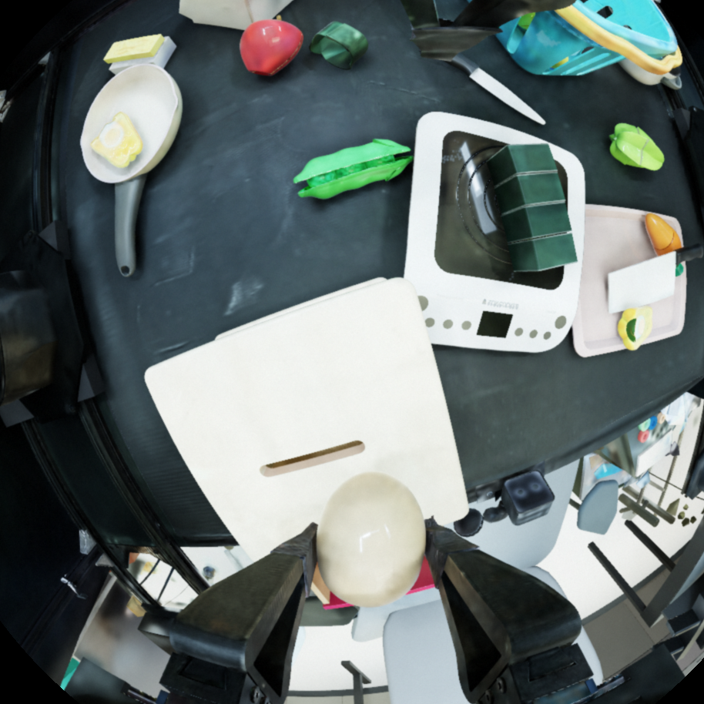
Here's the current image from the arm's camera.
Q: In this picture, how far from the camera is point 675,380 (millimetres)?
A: 271 mm.
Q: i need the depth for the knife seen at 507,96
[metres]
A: 0.197 m.
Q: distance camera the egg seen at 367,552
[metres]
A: 0.089 m.
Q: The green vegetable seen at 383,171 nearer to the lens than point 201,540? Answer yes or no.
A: Yes.
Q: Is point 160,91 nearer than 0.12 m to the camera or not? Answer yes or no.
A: No.
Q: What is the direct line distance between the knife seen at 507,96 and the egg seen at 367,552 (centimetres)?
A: 34.9 cm.
